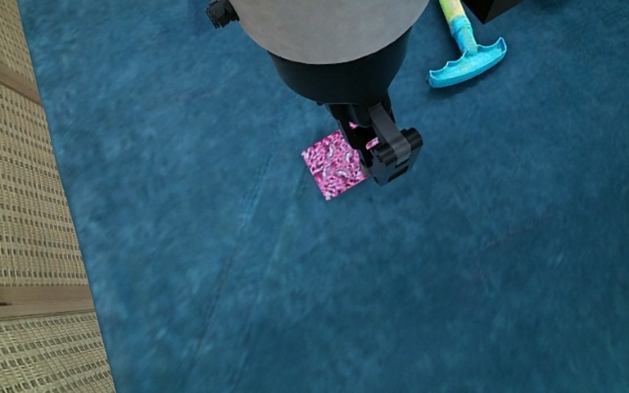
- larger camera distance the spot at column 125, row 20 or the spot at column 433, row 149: spot at column 125, row 20
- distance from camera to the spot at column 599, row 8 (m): 0.36
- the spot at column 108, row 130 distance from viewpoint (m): 0.41
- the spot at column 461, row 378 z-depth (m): 0.30
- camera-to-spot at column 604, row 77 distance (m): 0.35
